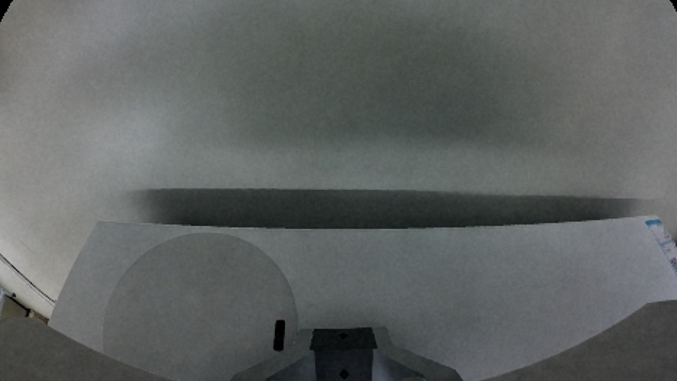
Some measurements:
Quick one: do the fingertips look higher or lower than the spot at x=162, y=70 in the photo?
The fingertips are lower in the photo.

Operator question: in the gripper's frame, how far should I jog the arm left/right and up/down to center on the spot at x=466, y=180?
Move the gripper 8.7 cm to the right and 6.6 cm up.

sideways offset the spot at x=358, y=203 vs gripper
Close to 1.2 cm to the right.

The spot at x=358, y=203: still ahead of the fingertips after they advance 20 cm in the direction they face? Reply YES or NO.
NO

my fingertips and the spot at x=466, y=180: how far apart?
Around 13.7 cm, I'd say.

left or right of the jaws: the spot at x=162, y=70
The answer is left.

